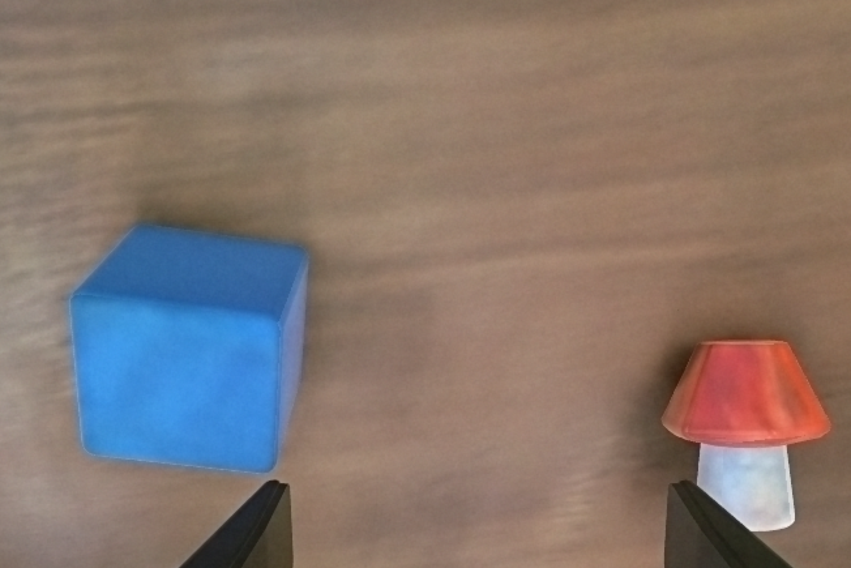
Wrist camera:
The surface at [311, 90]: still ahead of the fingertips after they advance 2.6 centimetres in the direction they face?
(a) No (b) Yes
b
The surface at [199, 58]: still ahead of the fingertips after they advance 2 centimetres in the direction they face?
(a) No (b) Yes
b
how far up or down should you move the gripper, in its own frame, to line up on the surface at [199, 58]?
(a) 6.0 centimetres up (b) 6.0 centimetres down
a
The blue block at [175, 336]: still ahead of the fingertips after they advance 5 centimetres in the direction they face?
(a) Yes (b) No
b
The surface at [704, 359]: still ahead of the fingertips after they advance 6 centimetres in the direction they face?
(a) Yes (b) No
b
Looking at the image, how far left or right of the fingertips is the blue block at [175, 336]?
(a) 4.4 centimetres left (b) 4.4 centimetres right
a
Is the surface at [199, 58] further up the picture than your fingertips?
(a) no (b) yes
b
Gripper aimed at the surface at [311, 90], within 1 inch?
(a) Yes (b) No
b
